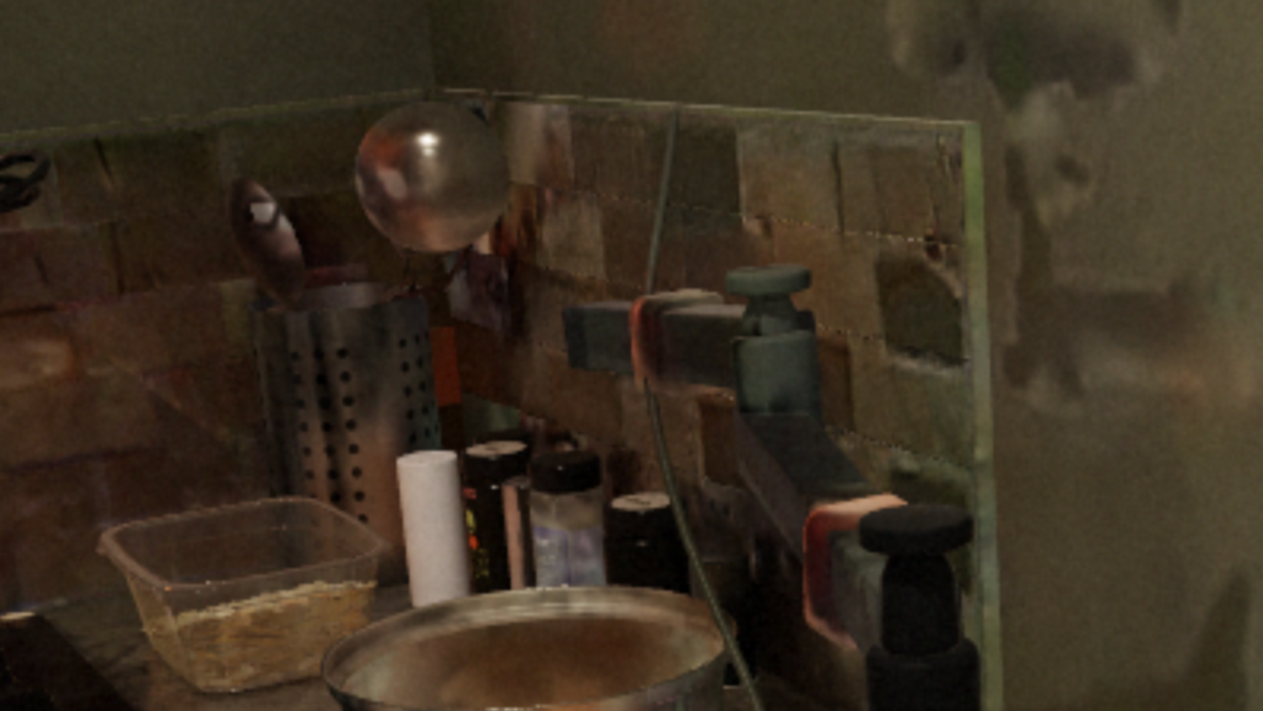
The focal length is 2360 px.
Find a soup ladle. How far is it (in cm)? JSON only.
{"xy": [420, 179], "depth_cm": 133.9}
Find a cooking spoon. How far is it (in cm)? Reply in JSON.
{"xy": [271, 265], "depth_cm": 144.8}
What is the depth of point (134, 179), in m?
1.476
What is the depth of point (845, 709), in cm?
118.8
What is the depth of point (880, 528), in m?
0.554
